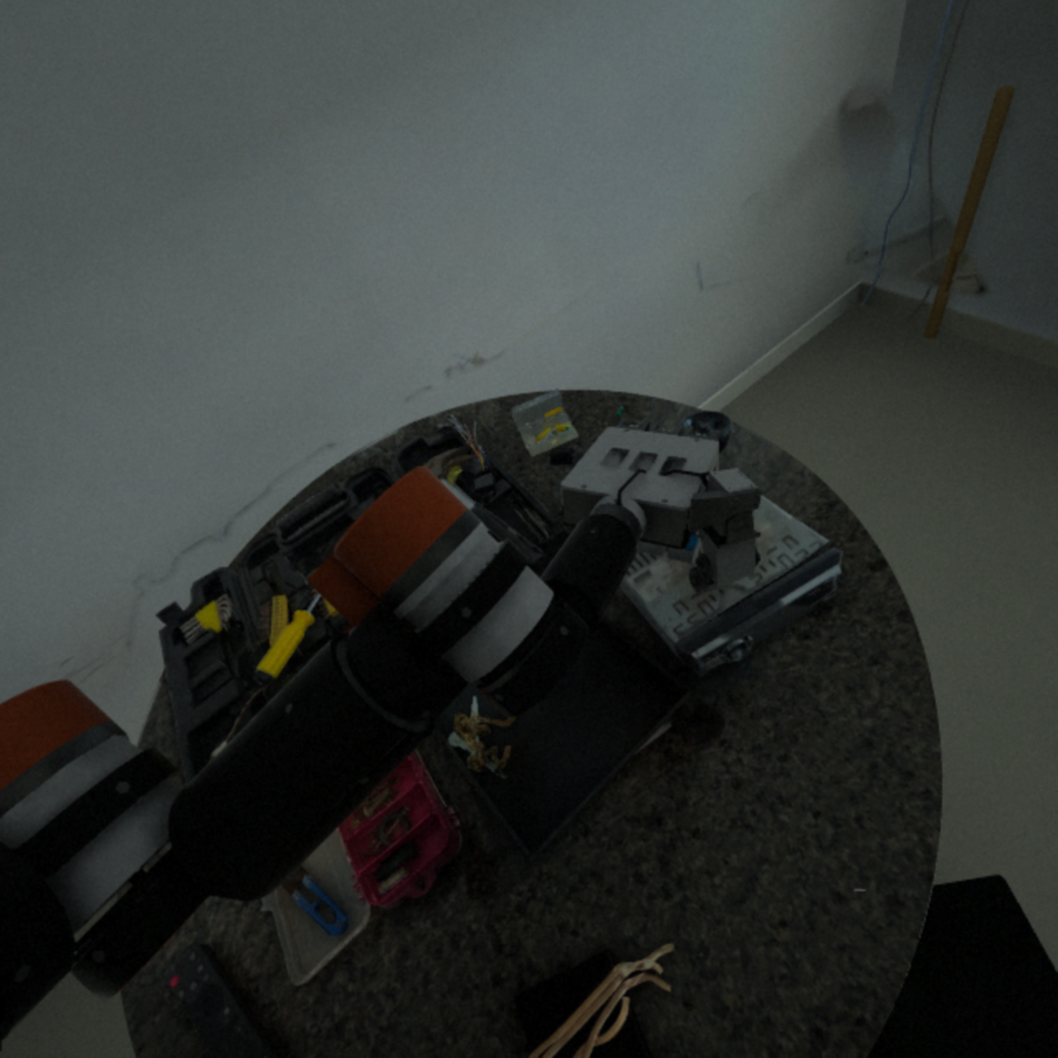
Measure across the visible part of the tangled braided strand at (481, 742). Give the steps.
True span ≈ 5.7 cm
Opposite edges: (479, 771), (484, 717)
Span in the image = √((484 − 479)² + (771 − 717)²) = 54 px
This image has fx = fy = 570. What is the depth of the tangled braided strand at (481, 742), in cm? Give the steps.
Depth = focal length × true span ÷ span in the image = 570 × 5.7 ÷ 54 = 60.2 cm
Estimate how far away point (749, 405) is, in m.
1.77
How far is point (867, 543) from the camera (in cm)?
63.0
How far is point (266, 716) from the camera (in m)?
0.30
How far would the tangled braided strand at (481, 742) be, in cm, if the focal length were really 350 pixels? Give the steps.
Depth = focal length × true span ÷ span in the image = 350 × 5.7 ÷ 54 = 36.9 cm
